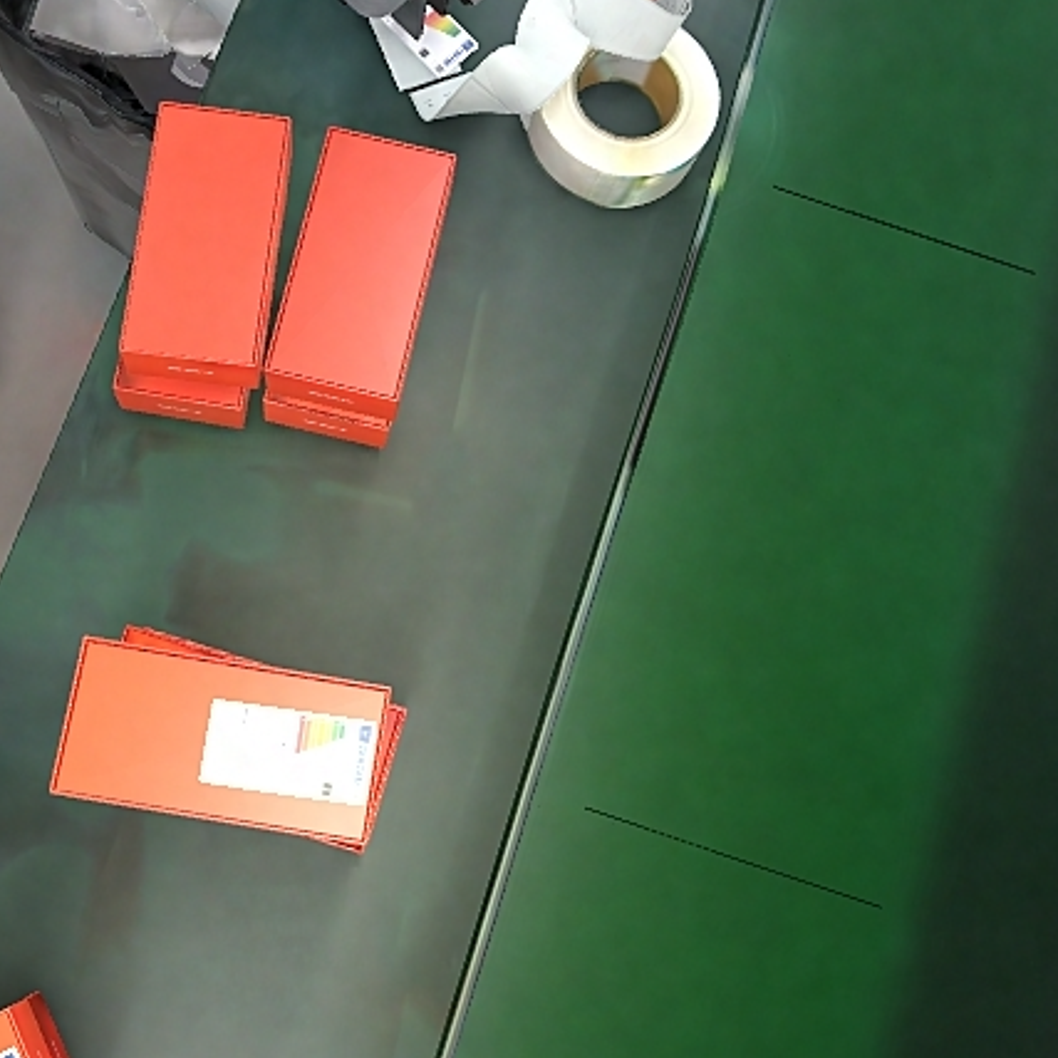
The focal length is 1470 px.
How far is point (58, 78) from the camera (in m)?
1.31
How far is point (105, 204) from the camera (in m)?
1.67
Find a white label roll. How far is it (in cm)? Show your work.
Pixel: (603, 11)
Opposite edges: (523, 11), (670, 190)
Size in the image = sqrt((670 - 523)**2 + (190 - 11)**2) = 232 px
Physical size ~ 17.7 cm
Distance = focal length * physical size / size in the image = 1470 * 17.7 / 232 = 112.2 cm
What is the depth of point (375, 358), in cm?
96.9
